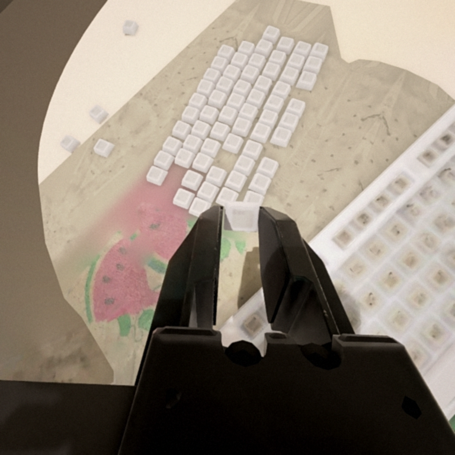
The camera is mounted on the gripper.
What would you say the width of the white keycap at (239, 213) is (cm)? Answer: It measures about 1.7 cm.
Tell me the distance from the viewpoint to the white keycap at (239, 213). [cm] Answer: Roughly 10.4 cm.
